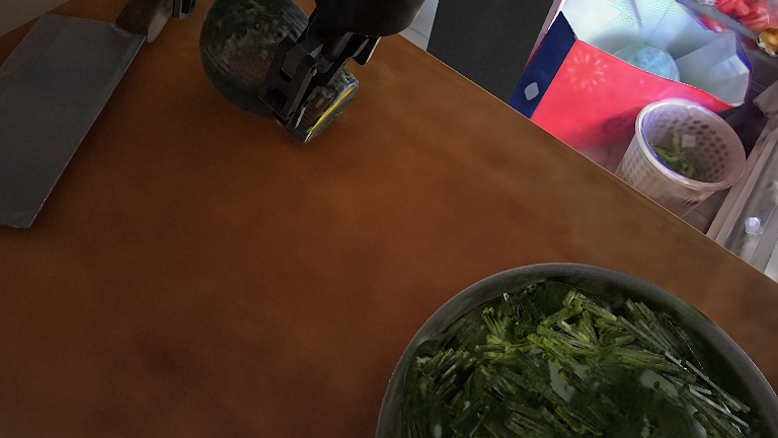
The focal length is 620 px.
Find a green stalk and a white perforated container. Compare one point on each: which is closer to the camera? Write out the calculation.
Green stalk: pixel (592, 347), depth ≈ 35.3 cm
White perforated container: pixel (727, 158), depth ≈ 145.0 cm
Comparison: 35.3 < 145.0
Closer: green stalk
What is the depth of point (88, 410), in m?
0.392
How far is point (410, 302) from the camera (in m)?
0.461
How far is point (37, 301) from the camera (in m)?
0.424
